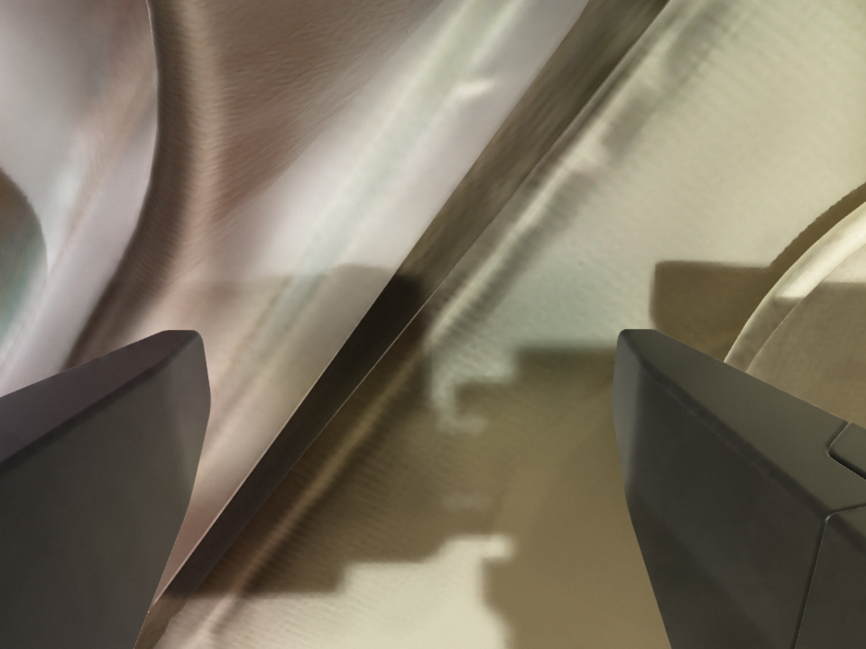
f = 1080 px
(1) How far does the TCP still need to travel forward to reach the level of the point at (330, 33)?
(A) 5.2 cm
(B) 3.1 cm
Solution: (A) 5.2 cm
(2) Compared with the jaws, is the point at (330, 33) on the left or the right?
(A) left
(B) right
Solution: (A) left
